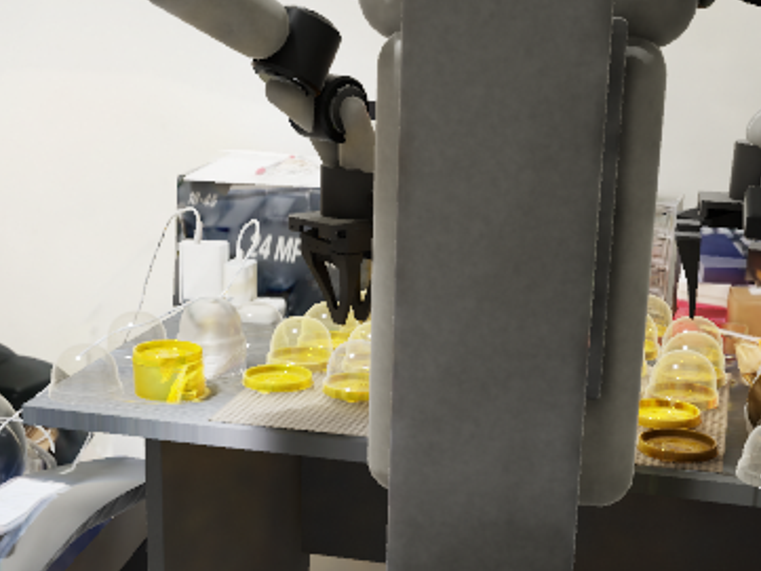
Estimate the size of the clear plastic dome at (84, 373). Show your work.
Real size ≈ 5.9 cm
Edge pixels: (52, 373), (118, 373)
Apparent size = 118 − 52 = 66 px
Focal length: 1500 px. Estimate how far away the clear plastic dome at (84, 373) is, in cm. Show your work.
Distance = focal length × real size ÷ apparent size = 1500 × 5.9 ÷ 66 = 134.1 cm
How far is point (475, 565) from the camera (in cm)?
81.2
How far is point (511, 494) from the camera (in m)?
0.796
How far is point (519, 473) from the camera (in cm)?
79.1
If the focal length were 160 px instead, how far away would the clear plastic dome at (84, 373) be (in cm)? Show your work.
Distance = focal length × real size ÷ apparent size = 160 × 5.9 ÷ 66 = 14.3 cm
